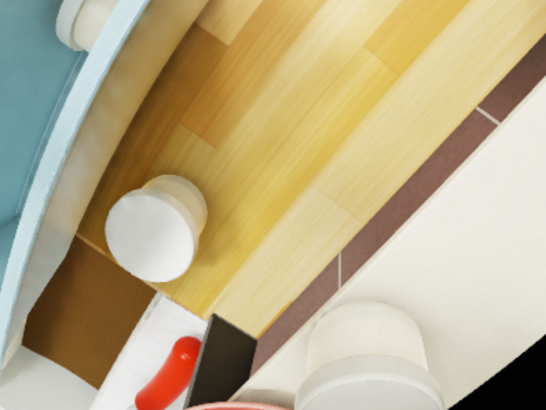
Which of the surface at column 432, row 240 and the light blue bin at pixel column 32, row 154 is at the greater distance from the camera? the light blue bin at pixel column 32, row 154
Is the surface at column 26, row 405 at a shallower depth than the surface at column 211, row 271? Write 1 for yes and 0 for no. 0
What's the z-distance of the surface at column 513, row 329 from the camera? roughly 136 millimeters
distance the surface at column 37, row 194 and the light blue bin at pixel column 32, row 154 roughly 164 millimeters
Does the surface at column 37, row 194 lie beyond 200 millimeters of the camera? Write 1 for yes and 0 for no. 0
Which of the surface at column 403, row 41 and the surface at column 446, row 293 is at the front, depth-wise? the surface at column 446, row 293
